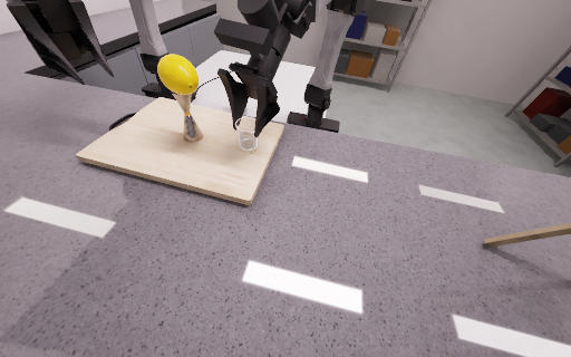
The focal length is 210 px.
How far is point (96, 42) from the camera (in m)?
0.406
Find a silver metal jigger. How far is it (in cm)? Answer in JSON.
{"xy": [193, 133], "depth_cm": 48.9}
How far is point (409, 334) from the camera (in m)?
0.299
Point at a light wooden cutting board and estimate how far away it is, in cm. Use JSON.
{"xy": [174, 161], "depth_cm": 45.2}
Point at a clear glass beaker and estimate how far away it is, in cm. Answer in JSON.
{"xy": [248, 128], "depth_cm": 48.9}
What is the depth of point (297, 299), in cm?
31.4
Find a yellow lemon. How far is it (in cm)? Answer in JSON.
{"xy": [170, 68], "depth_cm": 37.5}
